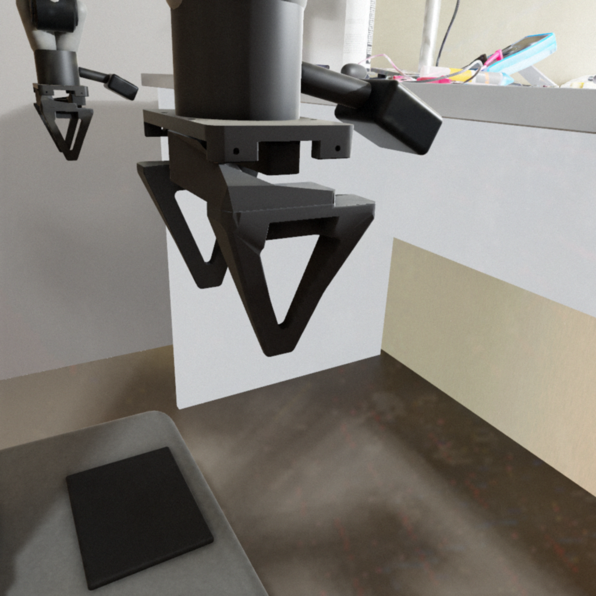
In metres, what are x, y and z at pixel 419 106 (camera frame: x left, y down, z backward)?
(-0.061, -0.097, -0.262)

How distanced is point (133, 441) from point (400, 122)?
2.341 ft

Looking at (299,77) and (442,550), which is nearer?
(299,77)

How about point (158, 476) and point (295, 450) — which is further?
point (295, 450)

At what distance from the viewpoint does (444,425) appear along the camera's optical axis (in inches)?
48.27

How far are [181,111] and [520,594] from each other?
2.983 feet

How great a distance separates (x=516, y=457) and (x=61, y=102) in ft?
3.58

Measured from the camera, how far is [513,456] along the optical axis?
44.58 inches

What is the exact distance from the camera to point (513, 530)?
37.10 inches

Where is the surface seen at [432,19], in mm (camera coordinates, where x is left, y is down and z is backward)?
(-272, -564, -1050)

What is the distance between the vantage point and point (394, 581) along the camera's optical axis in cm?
83.7

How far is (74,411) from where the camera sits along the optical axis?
4.010ft

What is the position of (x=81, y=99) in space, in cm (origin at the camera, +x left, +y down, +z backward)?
(32.4, -29.7, -77.5)

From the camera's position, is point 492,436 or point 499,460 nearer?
point 499,460

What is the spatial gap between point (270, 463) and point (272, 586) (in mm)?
286

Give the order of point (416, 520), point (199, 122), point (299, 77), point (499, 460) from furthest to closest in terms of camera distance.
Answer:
point (499, 460) > point (416, 520) > point (299, 77) > point (199, 122)

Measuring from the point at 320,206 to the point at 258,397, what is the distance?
114.9 cm

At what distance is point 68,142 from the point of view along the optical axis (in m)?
0.83

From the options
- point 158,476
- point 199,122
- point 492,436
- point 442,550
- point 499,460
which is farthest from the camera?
point 492,436

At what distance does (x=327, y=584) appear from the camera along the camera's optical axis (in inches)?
32.56

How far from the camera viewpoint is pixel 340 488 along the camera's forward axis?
102.3 centimetres

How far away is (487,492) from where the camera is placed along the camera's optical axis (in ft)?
3.37

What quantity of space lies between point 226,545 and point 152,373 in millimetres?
808
